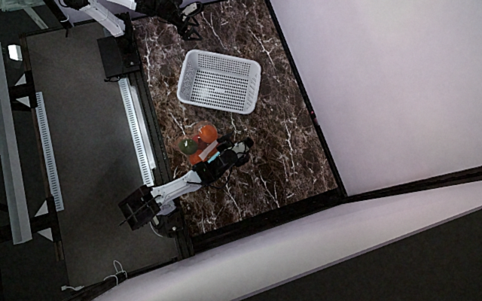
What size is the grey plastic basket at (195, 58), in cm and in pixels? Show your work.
True span ≈ 35.7 cm
Edge pixels: (180, 74), (258, 89)
Span in the image = √((258 − 180)² + (89 − 74)²) = 79 px
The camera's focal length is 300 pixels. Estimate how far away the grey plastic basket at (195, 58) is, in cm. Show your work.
Distance = focal length × true span ÷ span in the image = 300 × 35.7 ÷ 79 = 135.6 cm
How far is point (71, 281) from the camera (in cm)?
117.9
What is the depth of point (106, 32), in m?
1.46
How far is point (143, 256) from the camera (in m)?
1.22
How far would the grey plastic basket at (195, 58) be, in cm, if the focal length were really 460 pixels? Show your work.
Distance = focal length × true span ÷ span in the image = 460 × 35.7 ÷ 79 = 207.9 cm
